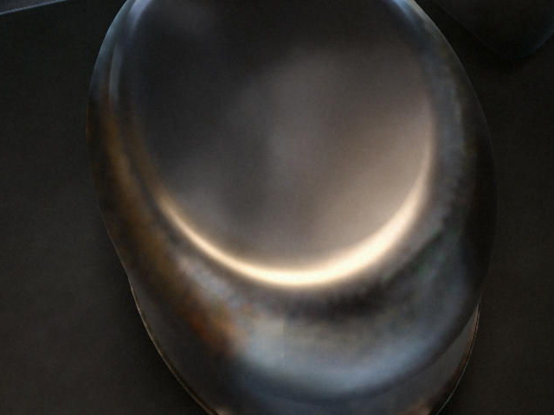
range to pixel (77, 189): 16.5 centimetres.
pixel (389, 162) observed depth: 10.0 centimetres.
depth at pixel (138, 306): 15.4 centimetres.
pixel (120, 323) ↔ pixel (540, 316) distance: 8.9 centimetres.
